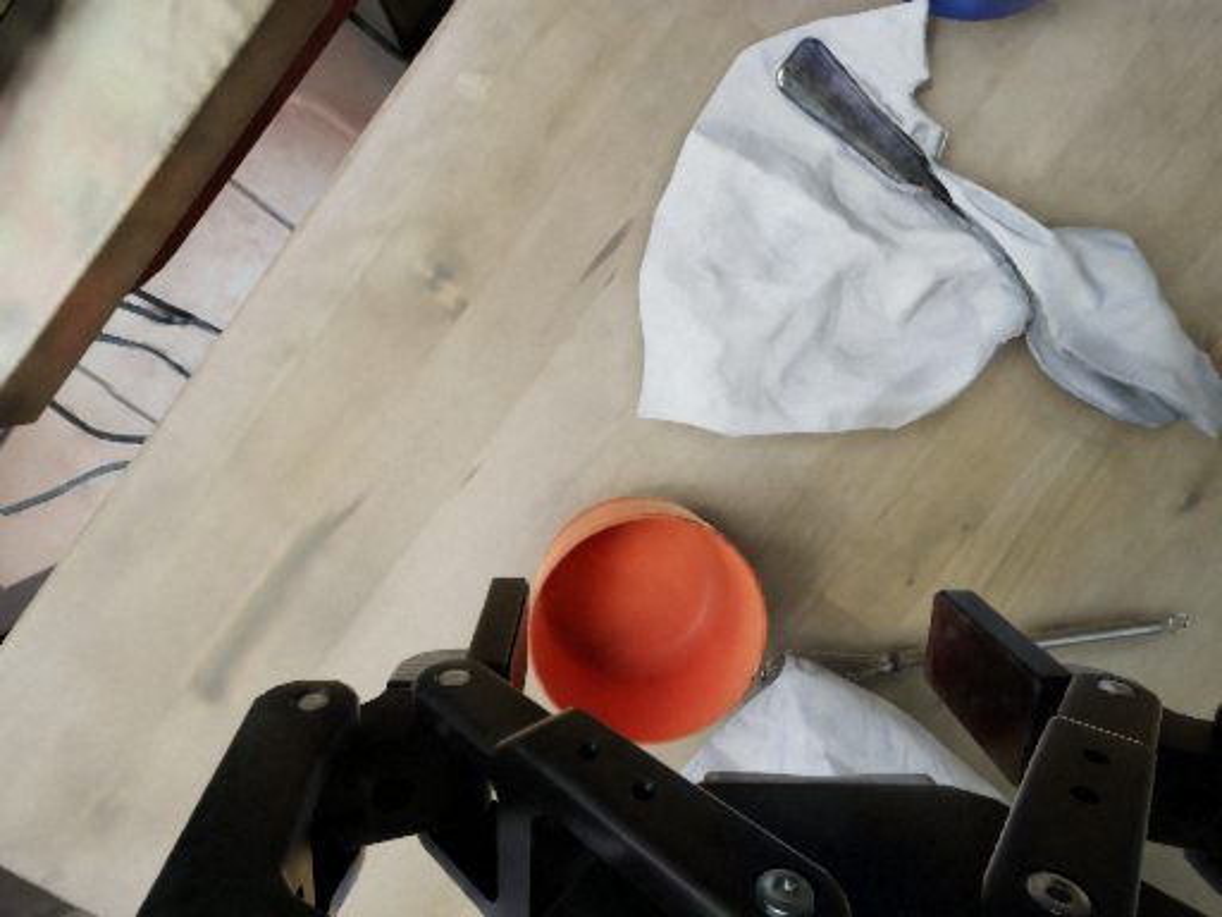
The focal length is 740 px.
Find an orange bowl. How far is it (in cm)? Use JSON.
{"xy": [647, 660], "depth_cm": 27.2}
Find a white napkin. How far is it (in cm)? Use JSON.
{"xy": [786, 271], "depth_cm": 25.7}
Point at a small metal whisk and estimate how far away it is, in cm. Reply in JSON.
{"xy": [1125, 629], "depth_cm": 28.8}
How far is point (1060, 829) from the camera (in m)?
0.08
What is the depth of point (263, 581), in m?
0.26
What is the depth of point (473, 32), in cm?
24.1
